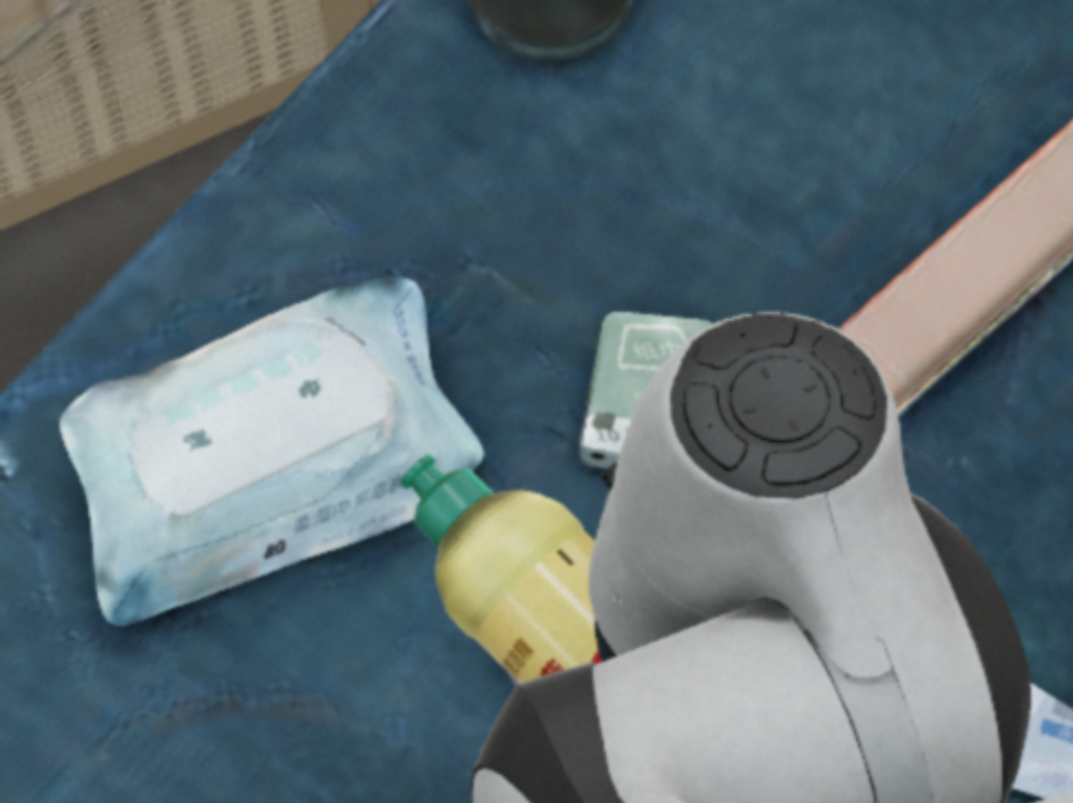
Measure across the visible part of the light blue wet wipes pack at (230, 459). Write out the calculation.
Actual size ≈ 17.1 cm
Opposite edges: (91, 514), (434, 380)
Size in the image = √((434 − 91)² + (514 − 380)²) = 368 px
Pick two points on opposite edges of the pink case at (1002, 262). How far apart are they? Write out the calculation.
Actual size ≈ 4.7 cm
Opposite edges: (962, 219), (1028, 291)
Size in the image = √((1028 − 962)² + (291 − 219)²) = 98 px
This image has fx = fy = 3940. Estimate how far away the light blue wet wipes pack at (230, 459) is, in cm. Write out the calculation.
Distance from the camera = focal length × actual size / size in the image = 3940 × 17.1 / 368 = 183.1 cm
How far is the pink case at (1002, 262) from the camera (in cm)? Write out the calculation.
Distance from the camera = focal length × actual size / size in the image = 3940 × 4.7 / 98 = 189.0 cm
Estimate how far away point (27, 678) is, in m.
1.78
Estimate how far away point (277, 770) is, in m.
1.77
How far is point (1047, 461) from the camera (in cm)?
184.6
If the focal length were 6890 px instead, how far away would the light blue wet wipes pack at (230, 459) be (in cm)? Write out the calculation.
Distance from the camera = focal length × actual size / size in the image = 6890 × 17.1 / 368 = 320.2 cm
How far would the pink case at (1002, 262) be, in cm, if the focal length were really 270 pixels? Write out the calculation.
Distance from the camera = focal length × actual size / size in the image = 270 × 4.7 / 98 = 12.9 cm
